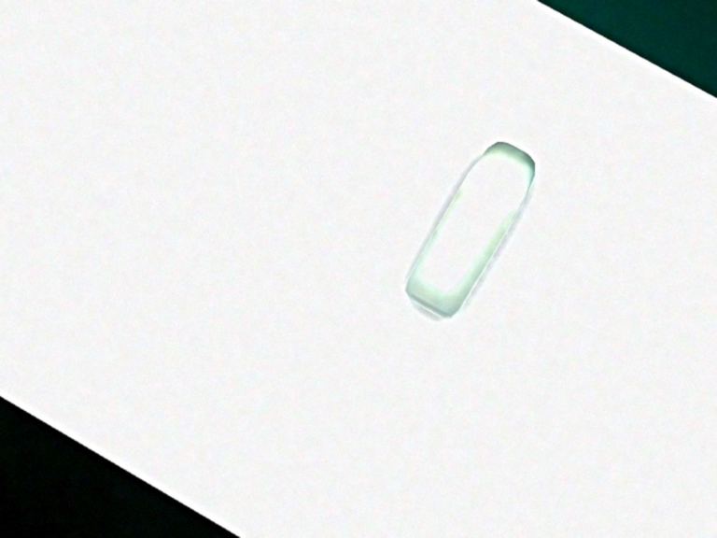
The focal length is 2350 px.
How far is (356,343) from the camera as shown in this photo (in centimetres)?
130.5

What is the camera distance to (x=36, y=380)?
1.311 metres

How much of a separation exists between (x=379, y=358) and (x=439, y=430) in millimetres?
52

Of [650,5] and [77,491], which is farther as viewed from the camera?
[77,491]

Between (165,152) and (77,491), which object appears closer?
(165,152)

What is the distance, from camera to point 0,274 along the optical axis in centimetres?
132.3

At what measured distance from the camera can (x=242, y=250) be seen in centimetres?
131.7

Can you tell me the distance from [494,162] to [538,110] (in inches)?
1.99

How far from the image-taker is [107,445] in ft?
4.274

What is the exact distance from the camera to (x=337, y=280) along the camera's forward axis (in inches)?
51.64

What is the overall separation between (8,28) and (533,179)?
12.29 inches

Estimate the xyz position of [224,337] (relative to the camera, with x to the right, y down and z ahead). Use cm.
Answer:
(-7.5, 3.8, 131.0)

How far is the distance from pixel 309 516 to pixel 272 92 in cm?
24.0

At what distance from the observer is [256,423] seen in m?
1.300

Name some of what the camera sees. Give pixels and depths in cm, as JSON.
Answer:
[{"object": "elongated rounded casing", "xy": [479, 240], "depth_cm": 128.4}]

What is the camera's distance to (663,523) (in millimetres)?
1279

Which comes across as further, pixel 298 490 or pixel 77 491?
pixel 77 491

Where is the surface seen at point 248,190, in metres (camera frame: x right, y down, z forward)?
(-0.062, -0.044, 1.323)
